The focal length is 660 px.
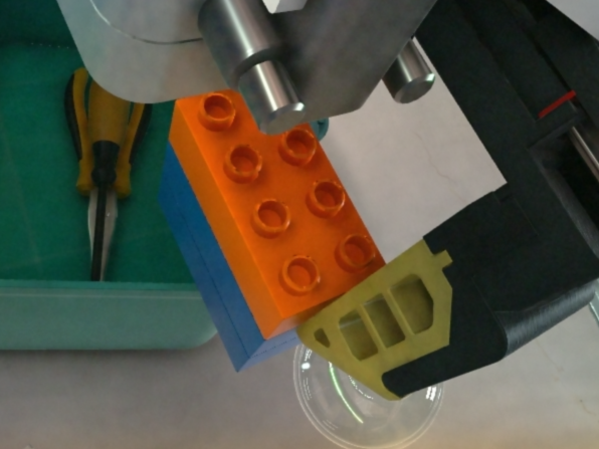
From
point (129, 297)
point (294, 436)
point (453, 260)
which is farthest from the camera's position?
point (294, 436)

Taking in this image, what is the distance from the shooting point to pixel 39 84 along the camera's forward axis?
1.379ft

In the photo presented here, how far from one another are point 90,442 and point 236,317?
8.26 inches

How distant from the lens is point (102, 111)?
0.40m

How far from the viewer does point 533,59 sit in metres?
0.10

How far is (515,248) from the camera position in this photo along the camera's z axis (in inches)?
4.17

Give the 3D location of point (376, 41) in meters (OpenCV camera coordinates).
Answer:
(0.008, -0.018, 0.066)

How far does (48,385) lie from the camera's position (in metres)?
0.35

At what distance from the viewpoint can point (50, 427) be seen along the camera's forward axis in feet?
1.13

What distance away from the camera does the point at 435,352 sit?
126mm

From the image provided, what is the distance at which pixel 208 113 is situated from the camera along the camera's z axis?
0.558ft

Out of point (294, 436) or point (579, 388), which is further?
point (579, 388)

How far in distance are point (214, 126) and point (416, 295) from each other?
0.07m

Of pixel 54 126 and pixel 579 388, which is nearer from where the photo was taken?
pixel 54 126

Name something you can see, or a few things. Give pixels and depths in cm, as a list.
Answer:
- screwdriver (105,143): 39.0 cm

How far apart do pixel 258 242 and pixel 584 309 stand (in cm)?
39.1

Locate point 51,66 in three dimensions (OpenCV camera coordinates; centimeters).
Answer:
(-16.2, -10.3, 42.8)

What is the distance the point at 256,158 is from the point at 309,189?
16 millimetres
